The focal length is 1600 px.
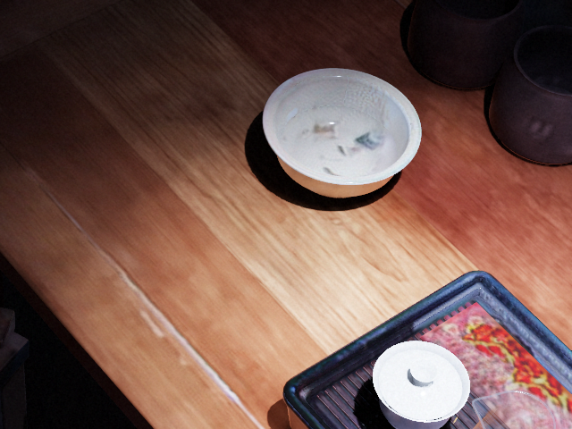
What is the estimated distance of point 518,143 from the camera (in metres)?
1.769

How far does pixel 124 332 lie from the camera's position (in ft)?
5.192

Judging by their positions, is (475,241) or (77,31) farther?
(77,31)

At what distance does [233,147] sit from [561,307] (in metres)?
0.397

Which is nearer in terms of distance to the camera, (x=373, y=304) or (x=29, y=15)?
(x=373, y=304)

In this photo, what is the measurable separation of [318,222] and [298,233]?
28 millimetres

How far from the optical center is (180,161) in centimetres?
173.9

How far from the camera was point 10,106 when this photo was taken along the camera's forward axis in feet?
5.805

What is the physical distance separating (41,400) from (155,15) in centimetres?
70.1

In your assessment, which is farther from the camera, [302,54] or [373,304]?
[302,54]

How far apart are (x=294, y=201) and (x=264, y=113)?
100mm

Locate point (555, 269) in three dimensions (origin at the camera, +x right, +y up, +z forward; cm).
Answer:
(28.4, -5.8, 168.7)

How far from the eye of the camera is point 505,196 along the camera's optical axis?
68.85 inches

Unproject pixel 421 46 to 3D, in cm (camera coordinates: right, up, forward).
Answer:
(15.5, 19.2, 183.3)

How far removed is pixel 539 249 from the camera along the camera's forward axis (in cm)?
170.3

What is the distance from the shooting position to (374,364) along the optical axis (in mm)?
1528

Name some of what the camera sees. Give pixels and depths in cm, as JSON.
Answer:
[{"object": "white lidded cup", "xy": [393, 416], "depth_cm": 144.1}, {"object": "white gaiwan lid", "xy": [404, 387], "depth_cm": 143.7}, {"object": "round bowl", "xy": [349, 151], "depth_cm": 175.9}]

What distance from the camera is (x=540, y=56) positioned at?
1.822 m
